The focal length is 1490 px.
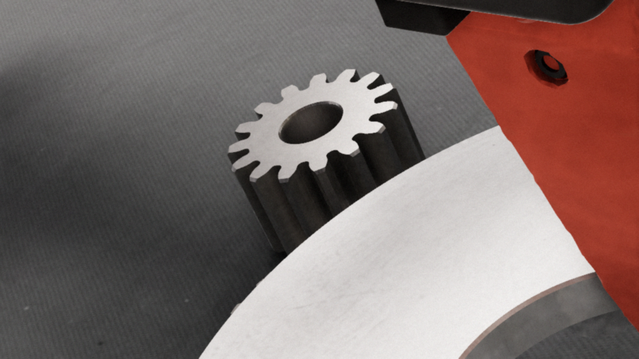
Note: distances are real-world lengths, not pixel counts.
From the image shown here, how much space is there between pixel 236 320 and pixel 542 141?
0.07 metres

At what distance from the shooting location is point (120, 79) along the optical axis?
457 mm

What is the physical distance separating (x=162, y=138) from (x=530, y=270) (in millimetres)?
218

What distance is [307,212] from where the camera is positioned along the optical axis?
1.092 feet

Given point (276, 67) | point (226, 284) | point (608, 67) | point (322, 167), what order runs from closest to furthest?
point (608, 67), point (322, 167), point (226, 284), point (276, 67)

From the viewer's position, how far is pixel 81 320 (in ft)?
1.18

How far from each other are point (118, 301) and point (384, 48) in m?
0.10

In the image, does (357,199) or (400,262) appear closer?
(400,262)

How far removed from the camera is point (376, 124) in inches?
13.03

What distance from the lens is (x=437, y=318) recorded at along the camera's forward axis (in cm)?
21.3

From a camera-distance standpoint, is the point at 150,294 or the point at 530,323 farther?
the point at 150,294

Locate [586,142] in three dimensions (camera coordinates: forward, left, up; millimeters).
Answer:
(176, -31, 4)

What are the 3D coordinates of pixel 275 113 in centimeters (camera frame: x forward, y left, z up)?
(35.2, 1.0, 1.5)

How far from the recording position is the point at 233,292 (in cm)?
34.6

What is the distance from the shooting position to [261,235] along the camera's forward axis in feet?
1.18

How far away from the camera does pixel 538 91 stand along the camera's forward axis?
0.573 ft

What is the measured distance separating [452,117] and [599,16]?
21.2 cm

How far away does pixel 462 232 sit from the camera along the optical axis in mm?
226

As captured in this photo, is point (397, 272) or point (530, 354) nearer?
point (397, 272)

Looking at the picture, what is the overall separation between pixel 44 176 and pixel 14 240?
2.8 centimetres

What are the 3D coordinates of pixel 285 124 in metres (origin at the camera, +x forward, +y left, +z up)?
(0.347, 0.008, 0.013)

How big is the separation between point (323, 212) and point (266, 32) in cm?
12.0

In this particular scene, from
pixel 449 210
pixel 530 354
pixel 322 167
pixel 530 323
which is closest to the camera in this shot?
pixel 530 323
